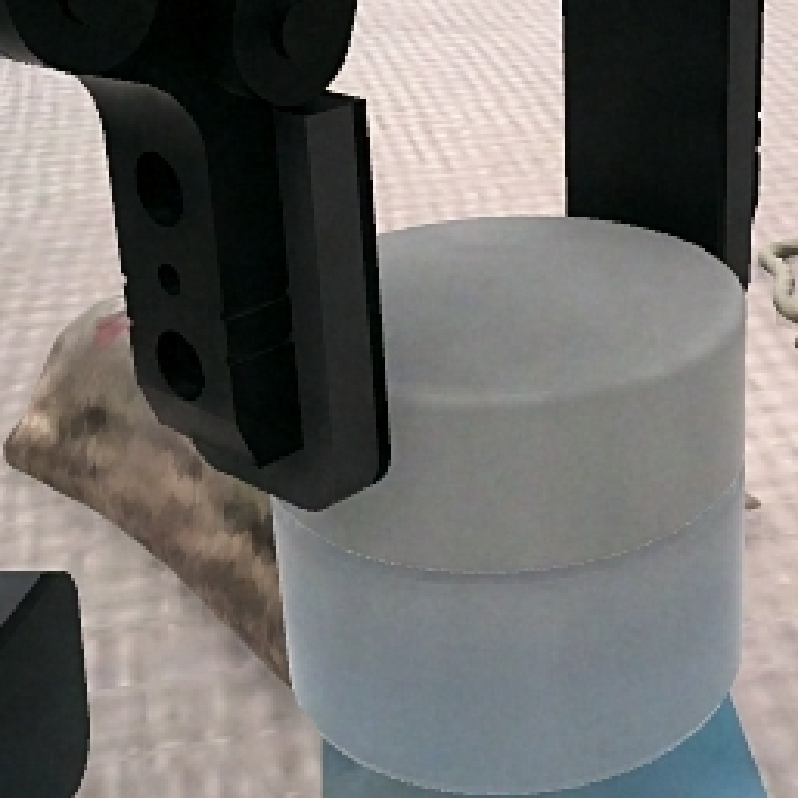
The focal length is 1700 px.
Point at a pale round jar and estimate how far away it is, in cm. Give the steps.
Pixel: (420, 647)
Opposite edges: (289, 652), (741, 619)
Span in pixels = √((741 - 289)² + (652 - 619)²) = 453 px
Physical span ≈ 4.7 cm
Depth = focal length × physical span / span in pixels = 1700 × 4.7 / 453 = 17.6 cm
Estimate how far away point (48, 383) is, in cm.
37.8
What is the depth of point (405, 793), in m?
0.197
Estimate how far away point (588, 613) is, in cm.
16.1
